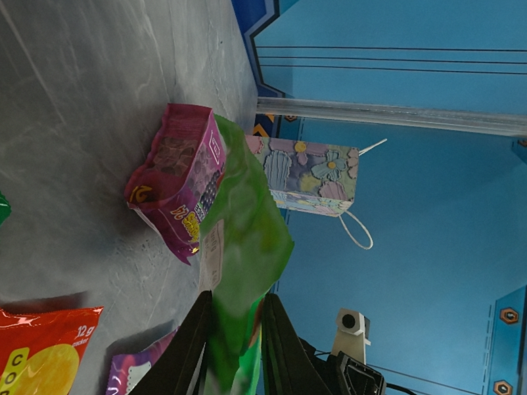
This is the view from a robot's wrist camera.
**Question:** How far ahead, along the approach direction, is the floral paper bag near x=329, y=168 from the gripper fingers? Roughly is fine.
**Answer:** roughly 15in

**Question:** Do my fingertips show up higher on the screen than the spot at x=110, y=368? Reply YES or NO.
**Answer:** YES

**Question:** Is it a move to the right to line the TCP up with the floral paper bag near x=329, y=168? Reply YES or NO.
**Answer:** YES

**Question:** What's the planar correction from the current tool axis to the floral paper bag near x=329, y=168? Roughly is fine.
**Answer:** 6in right / 4in down

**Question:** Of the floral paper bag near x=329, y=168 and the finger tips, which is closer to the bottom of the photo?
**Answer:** the finger tips

